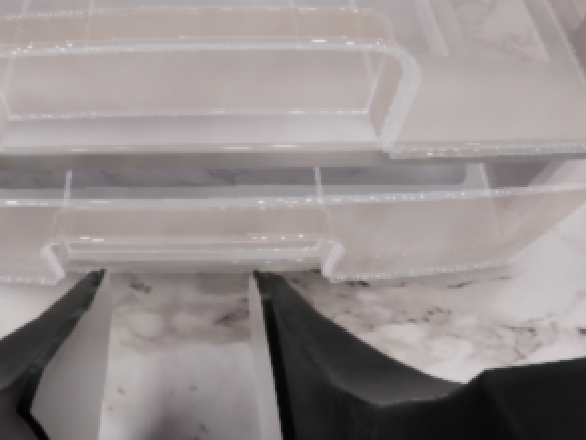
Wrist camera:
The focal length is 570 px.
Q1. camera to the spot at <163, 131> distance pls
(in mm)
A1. It's 115 mm away.

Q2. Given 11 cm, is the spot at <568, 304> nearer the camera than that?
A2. No.

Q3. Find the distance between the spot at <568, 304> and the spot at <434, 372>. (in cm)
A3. 6.2 cm or so.

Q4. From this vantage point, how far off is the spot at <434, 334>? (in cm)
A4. Around 18.3 cm.

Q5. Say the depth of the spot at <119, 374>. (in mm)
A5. 162 mm.

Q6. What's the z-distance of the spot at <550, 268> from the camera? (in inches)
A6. The camera is 7.9 in from the spot at <550, 268>.

